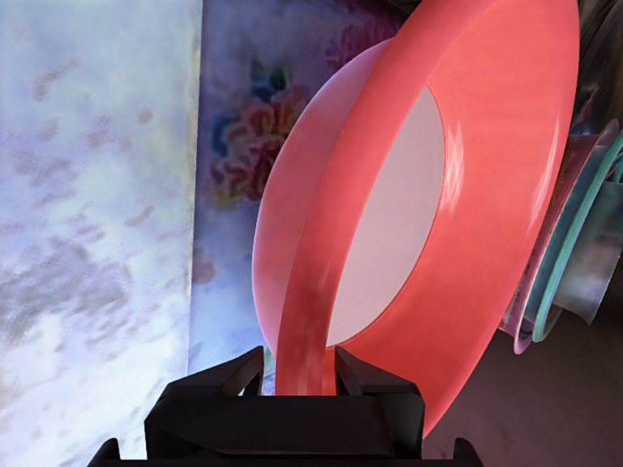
The approach-axis offset between the TCP and the point at <542, 200> is 20.0cm.
The approach-axis offset between the TCP and the point at <607, 159> is 24.1cm.
The approach-axis offset between the TCP and the point at <537, 143> is 18.5cm.
The lateral offset of the point at <537, 143> from the gripper fingertips is 22.7cm to the right.
The left/right displacement of the point at <542, 200> relative to the tool tip is 25.0cm to the right.
To line the gripper up with the point at <607, 159>, it should move 34.4cm to the right and 9.9cm up.
